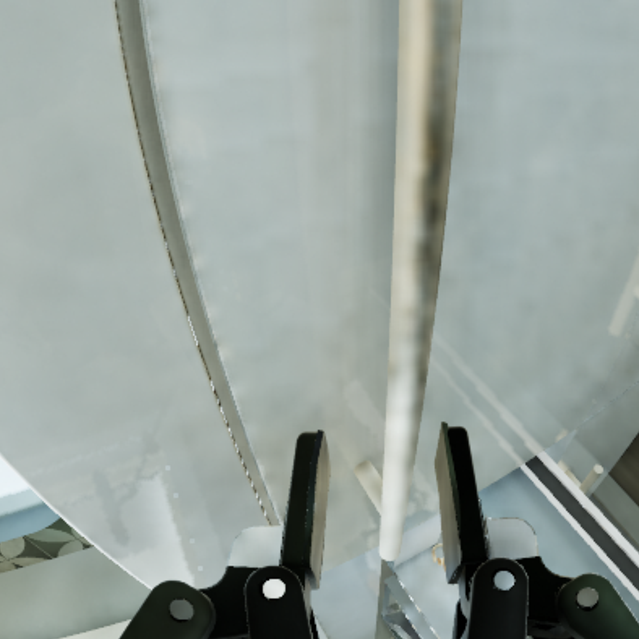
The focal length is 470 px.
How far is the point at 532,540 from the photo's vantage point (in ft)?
0.289

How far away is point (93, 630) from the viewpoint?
82.8 centimetres

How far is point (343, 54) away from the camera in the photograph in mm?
85

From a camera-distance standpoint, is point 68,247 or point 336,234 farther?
point 336,234

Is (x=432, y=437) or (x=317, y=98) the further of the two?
(x=432, y=437)

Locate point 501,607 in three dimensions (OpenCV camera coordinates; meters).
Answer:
(0.034, 0.057, 0.074)

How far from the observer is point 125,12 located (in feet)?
0.271

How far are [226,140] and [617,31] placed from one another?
0.412ft

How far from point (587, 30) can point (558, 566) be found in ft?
1.014

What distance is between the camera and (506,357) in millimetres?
190

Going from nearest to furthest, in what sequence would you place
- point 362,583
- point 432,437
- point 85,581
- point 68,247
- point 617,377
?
point 68,247, point 432,437, point 617,377, point 362,583, point 85,581

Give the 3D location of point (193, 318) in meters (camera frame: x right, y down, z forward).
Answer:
(-0.040, 0.000, 0.143)

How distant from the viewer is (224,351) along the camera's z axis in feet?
0.397

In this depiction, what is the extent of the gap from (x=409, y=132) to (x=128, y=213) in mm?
57

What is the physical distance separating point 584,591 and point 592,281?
15.4 cm

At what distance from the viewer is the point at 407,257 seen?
0.087m

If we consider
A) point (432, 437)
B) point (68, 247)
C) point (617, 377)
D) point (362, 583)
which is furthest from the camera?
point (362, 583)

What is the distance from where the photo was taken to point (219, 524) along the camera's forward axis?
0.177 metres

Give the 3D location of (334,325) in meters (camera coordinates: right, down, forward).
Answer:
(0.004, 0.002, 0.133)

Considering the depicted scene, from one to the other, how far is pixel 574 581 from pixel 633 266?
18.5cm

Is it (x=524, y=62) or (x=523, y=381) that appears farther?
(x=523, y=381)

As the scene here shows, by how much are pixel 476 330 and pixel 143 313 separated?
0.117 meters

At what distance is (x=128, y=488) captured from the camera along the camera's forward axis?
5.52 inches
